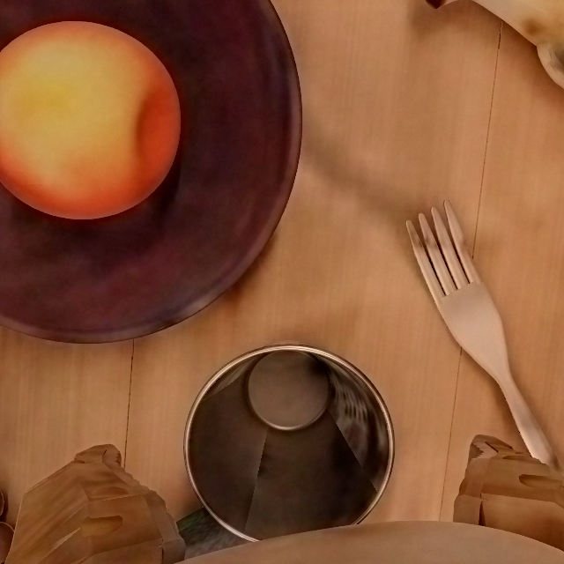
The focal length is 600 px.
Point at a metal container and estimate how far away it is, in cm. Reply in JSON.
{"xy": [293, 421], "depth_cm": 27.6}
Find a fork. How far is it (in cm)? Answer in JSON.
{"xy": [460, 315], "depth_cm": 27.1}
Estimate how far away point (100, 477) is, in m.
0.124
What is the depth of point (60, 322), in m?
0.233
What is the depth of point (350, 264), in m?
0.272
